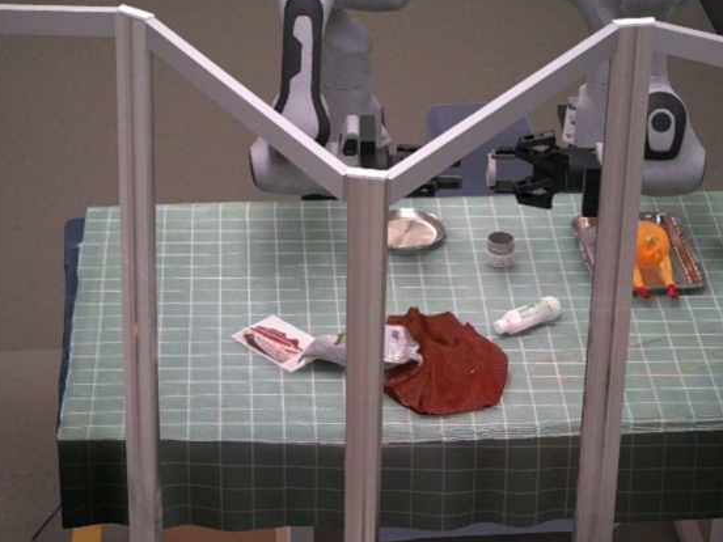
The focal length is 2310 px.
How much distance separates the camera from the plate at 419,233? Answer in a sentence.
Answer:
The plate at 419,233 has a depth from the camera of 3.96 m.
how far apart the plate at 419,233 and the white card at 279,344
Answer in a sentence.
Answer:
Going straight from the plate at 419,233 to the white card at 279,344 covers 0.42 m.
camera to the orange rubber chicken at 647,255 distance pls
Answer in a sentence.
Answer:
Seen from the camera, the orange rubber chicken at 647,255 lies at a depth of 3.80 m.
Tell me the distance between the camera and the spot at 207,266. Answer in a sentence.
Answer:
From the viewpoint of this photo, the spot at 207,266 is 3.85 m away.
